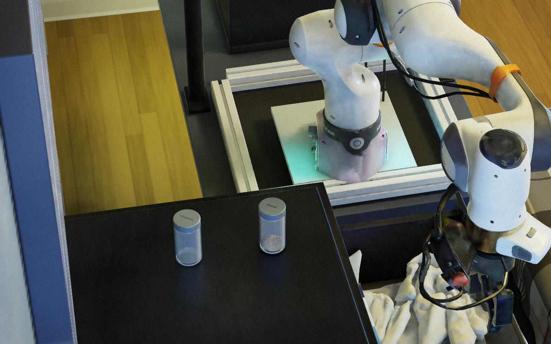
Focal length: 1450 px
Operator: Need depth of the clear jar @ (185, 253) from the camera.
1) 2299 centimetres
2) 236 centimetres
3) 505 centimetres
4) 1077 centimetres
Robot: 2
Operator: Depth estimate for pixel (355, 254), please.
1) 138 centimetres
2) 255 centimetres
Robot: 2
Operator: What depth does the camera see pixel (233, 198) at?
1) 498 centimetres
2) 252 centimetres
Robot: 2
